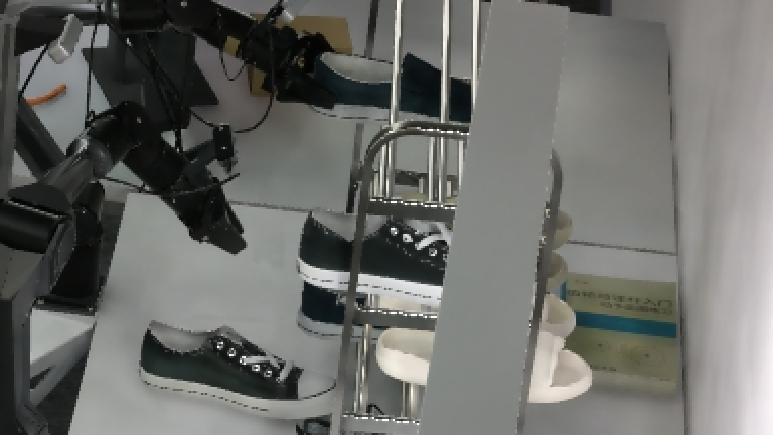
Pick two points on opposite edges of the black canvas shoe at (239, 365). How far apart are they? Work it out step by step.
True size: about 8.9 cm
Endpoints: (230, 406), (245, 340)
Apparent size = sqrt((245 - 230)^2 + (406 - 340)^2) = 68 px
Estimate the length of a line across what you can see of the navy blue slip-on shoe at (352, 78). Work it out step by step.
True size: about 9.1 cm
Endpoints: (347, 122), (355, 54)
Apparent size = sqrt((355 - 347)^2 + (122 - 54)^2) = 68 px
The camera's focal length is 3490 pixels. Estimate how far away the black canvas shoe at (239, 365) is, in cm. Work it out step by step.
Distance from the camera = focal length * true size / apparent size = 3490 * 8.9 / 68 = 456.8 cm
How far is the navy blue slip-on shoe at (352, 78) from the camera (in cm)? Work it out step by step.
Distance from the camera = focal length * true size / apparent size = 3490 * 9.1 / 68 = 467.0 cm
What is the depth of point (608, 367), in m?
4.686
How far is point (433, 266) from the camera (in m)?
4.103
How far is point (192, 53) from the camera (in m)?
5.065
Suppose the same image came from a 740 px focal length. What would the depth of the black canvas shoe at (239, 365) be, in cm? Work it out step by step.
Distance from the camera = focal length * true size / apparent size = 740 * 8.9 / 68 = 96.9 cm
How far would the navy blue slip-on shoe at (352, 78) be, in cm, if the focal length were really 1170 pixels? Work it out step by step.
Distance from the camera = focal length * true size / apparent size = 1170 * 9.1 / 68 = 156.6 cm
